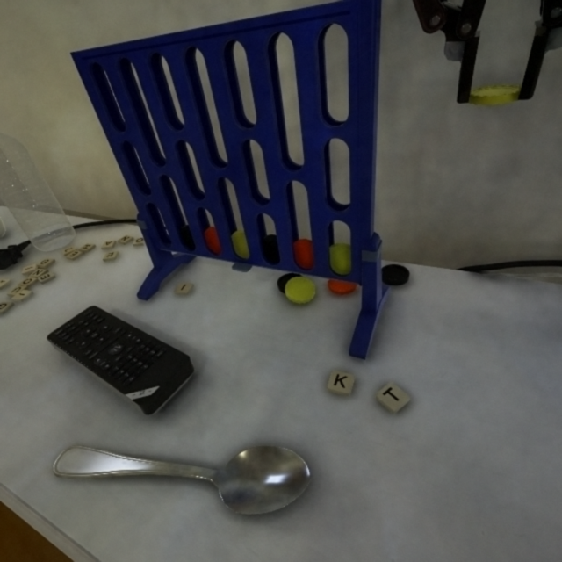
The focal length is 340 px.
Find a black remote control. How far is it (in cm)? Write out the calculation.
Location: (137, 366)
Opposite edges: (100, 381), (139, 329)
Size in pixels = sqrt((139 - 100)**2 + (381 - 329)**2) = 65 px
Physical size ~ 5.6 cm
Distance = focal length * physical size / size in pixels = 340 * 5.6 / 65 = 29.3 cm
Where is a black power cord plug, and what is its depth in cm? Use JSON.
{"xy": [14, 253], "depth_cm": 52.8}
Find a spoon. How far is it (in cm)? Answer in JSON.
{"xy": [271, 484], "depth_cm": 21.8}
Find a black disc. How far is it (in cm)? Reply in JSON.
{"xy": [399, 272], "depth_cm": 37.4}
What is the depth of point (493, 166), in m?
0.337
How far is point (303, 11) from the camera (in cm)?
19.5
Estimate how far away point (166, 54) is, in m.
0.248
